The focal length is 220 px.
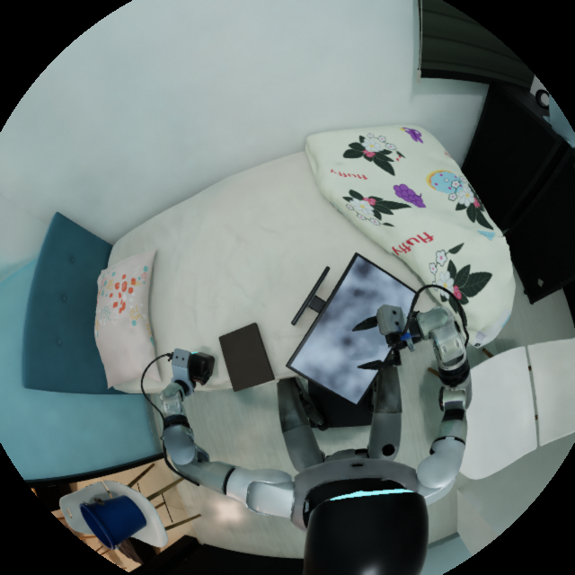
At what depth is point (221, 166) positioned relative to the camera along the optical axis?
92.7 centimetres

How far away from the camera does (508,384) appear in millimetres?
486

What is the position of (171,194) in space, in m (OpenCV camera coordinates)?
(-0.599, -0.479, 0.984)

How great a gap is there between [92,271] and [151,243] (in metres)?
0.429

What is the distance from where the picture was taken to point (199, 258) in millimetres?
913

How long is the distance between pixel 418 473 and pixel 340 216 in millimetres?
808

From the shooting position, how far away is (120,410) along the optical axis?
0.971 meters

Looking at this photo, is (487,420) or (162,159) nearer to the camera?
(487,420)

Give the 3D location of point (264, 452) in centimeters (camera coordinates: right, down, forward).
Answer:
(-12.4, 89.0, 98.4)

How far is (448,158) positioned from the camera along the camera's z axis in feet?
2.293

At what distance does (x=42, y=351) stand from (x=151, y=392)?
22.91 inches

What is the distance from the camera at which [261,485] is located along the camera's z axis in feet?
0.832

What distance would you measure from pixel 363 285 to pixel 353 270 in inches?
2.05

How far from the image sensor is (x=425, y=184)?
0.690 m

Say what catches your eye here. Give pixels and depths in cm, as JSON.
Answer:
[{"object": "pink patterned pillow", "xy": [126, 325], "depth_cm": 74.5}, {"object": "cream folded quilt", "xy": [436, 217], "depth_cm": 60.8}, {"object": "dark brown rectangular slab", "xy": [242, 345], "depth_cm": 71.9}]

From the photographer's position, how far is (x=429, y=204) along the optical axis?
0.654 meters

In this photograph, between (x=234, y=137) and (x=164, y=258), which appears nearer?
(x=234, y=137)

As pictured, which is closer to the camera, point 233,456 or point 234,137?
point 234,137
